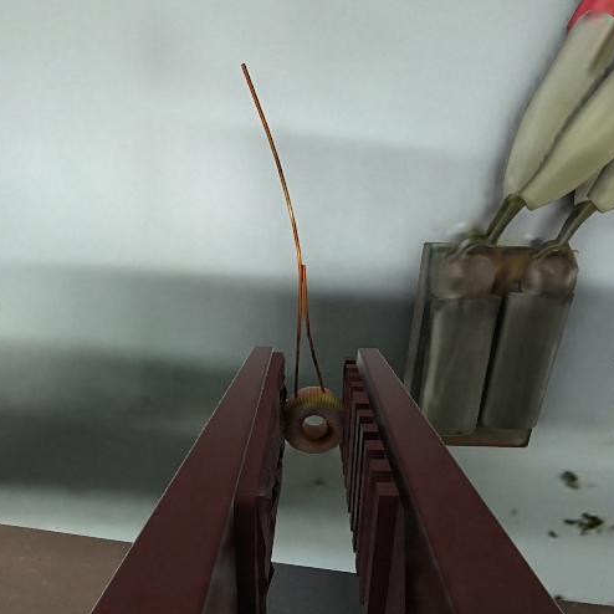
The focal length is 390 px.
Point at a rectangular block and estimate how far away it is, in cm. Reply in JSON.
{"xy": [480, 361], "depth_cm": 11.5}
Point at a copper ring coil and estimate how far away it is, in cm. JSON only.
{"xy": [313, 440], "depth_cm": 7.6}
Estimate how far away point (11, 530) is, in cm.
108.8
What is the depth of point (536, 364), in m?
0.116
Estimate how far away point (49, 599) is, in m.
1.181
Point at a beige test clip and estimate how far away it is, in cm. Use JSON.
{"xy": [567, 151], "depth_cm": 9.1}
